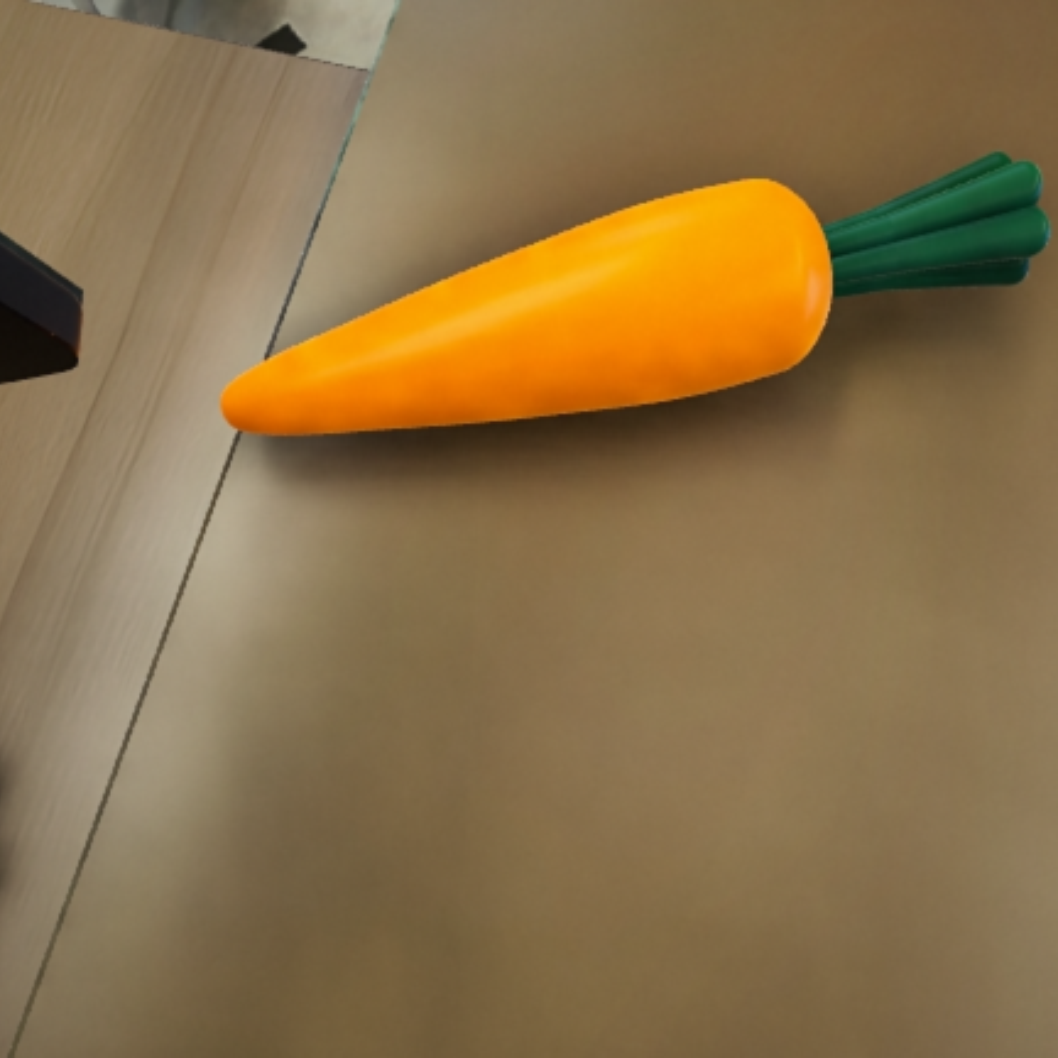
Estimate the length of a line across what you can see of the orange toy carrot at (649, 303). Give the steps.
Real span: about 12.5 cm
Endpoints: (220, 411), (1038, 207)
Span in the image = sqrt((1038 - 220)^2 + (411 - 207)^2) = 843 px
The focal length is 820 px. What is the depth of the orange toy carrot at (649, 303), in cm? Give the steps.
Depth = focal length * real span / span in the image = 820 * 12.5 / 843 = 12.2 cm
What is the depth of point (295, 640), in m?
0.133
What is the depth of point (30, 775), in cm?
25.6
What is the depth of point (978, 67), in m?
0.158
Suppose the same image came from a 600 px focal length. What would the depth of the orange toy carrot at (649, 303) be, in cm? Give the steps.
Depth = focal length * real span / span in the image = 600 * 12.5 / 843 = 8.9 cm
